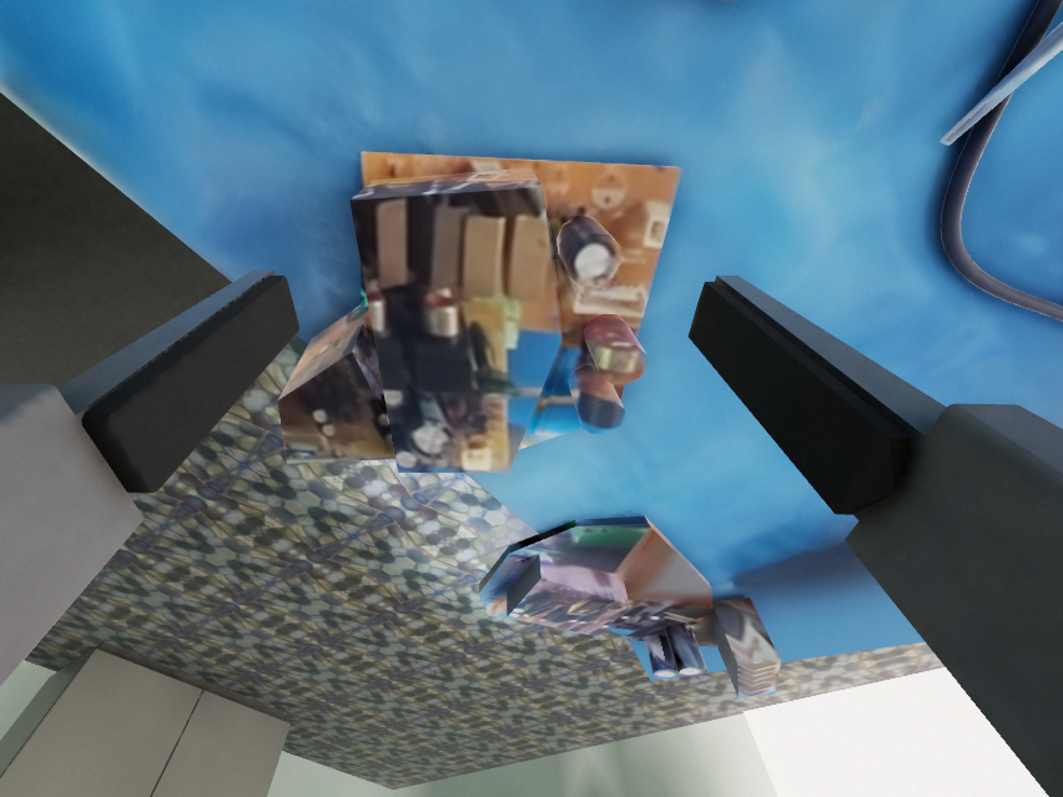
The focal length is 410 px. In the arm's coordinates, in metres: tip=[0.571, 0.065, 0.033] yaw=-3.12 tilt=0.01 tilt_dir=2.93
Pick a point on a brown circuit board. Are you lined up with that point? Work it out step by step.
Brown circuit board: at (520, 275)
Spot straight below the gripper: (491, 272)
Offset right in the image ≈ 0.007 m
Offset up in the image ≈ -0.001 m
Image right, in the arm's axes = (cos(yaw), sin(yaw)) = (cos(-3.12), sin(-3.12)) = (-1.000, -0.022)
Image up, in the arm's axes = (-sin(yaw), cos(yaw)) = (0.022, -1.000)
Move = offset right · image right + offset up · image up = 0.007 · (-1.000, -0.022) + (-0.001) · (0.022, -1.000) = (-0.007, 0.001) m
New position = tip + move = (0.571, 0.065) + (-0.007, 0.001) = (0.564, 0.066) m
Length of the move = √((-0.007)² + 0.001²) = 0.007 m
Lined up (within 0.02 m)? 0.007 < 0.02, so yes
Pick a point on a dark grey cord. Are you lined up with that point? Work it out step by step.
Dark grey cord: at (962, 262)
Spot straight below the gripper: (491, 272)
Offset right in the image ≈ 0.136 m
Offset up in the image ≈ -0.004 m
Image right, in the arm's axes = (cos(yaw), sin(yaw)) = (cos(-3.12), sin(-3.12)) = (-1.000, -0.022)
Image up, in the arm's axes = (-sin(yaw), cos(yaw)) = (0.022, -1.000)
Move = offset right · image right + offset up · image up = 0.136 · (-1.000, -0.022) + (-0.004) · (0.022, -1.000) = (-0.136, 0.001) m
New position = tip + move = (0.571, 0.065) + (-0.136, 0.001) = (0.435, 0.066) m
Length of the move = √((-0.136)² + 0.001²) = 0.136 m
Lined up (within 0.02 m)? 0.136 ≥ 0.02, so no
